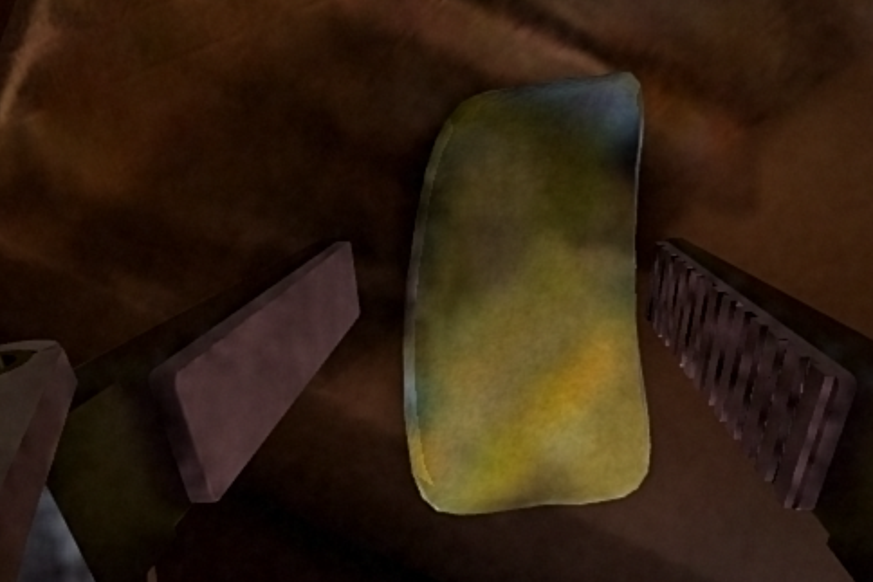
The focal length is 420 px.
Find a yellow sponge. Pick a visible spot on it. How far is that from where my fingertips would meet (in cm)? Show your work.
Where the fingertips would meet: pixel (501, 266), depth ≈ 11.0 cm
Yellow sponge: pixel (502, 211), depth ≈ 9.5 cm
Forward = object depth − fingertip depth = 9.5 − 11.0 = -1.5 cm
Right of the fingertips ≈ 0.0 cm
Down from the fingertips ≈ -1.2 cm
Total distance = √(forward² + right² + down²) = √((-1.5)² + 0.0² + (-1.2)²) = 1.9 cm
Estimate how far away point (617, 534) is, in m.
0.125
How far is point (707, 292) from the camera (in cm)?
7.2
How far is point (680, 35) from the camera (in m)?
0.117
